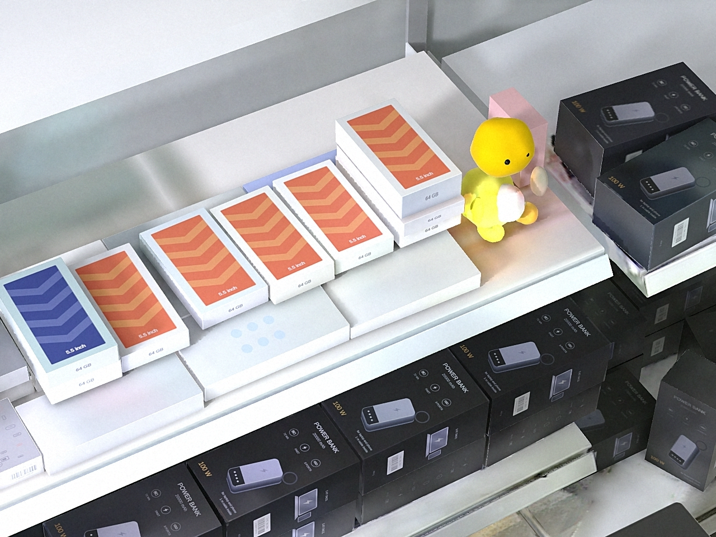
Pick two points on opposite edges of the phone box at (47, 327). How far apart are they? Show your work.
True size ≈ 8.5 cm
Edges: (21, 343), (90, 302)
Apparent size = √((90 − 21)² + (343 − 302)²) = 80 px
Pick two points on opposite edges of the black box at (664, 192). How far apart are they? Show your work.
True size ≈ 12.5 cm
Edges: (643, 152), (693, 246)
Apparent size = √((693 − 643)² + (246 − 152)²) = 106 px
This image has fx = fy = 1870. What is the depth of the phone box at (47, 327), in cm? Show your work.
Depth = focal length × true size / apparent size = 1870 × 8.5 / 80 = 198.7 cm
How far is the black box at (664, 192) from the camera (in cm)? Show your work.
Depth = focal length × true size / apparent size = 1870 × 12.5 / 106 = 220.5 cm
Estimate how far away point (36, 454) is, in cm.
191.7
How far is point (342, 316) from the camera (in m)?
2.056
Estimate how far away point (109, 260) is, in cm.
207.4
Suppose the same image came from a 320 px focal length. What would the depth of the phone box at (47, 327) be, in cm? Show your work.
Depth = focal length × true size / apparent size = 320 × 8.5 / 80 = 34.0 cm
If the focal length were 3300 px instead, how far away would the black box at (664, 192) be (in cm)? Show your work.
Depth = focal length × true size / apparent size = 3300 × 12.5 / 106 = 389.2 cm
